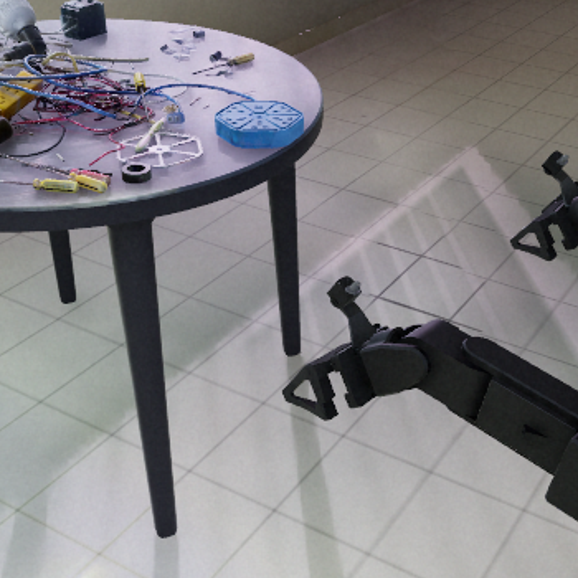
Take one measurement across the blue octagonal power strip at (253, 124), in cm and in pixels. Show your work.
Actual span ≈ 14.9 cm
Edge pixels: (215, 124), (303, 124)
Span in pixels = 303 - 215 = 88 px
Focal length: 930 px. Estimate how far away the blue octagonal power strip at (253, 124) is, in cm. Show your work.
Depth = focal length × actual span / span in pixels = 930 × 14.9 / 88 = 157.5 cm
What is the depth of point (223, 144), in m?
1.564
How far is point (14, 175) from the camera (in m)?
1.434
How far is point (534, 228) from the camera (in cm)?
138.6
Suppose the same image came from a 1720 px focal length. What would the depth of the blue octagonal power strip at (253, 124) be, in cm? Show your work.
Depth = focal length × actual span / span in pixels = 1720 × 14.9 / 88 = 291.2 cm
